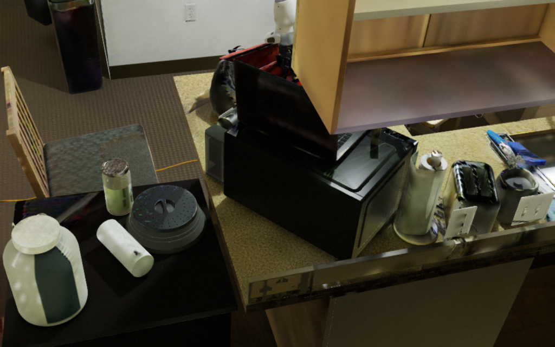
**Quick one: the protein powder tub located at <61, 286> or the round microwave cover located at <159, 241>, which is farther out from the camera?**
The round microwave cover

**Depth to the paper towel roll located at <423, 180>, please. Use centimetres. No need to be exact.**
202 cm

**Tell me how far into the scene the point at <464, 148> sits, measured from the camera. Use centimetres. No need to be exact.**
259 cm

**The point at <455, 203>: more than 500 cm from the lens or not?**
No

**camera to the point at <533, 271> distance pls
Use centimetres. No need to be exact.**
328 cm

**Is the point at <182, 61> less than 900 cm from the camera?**
Yes

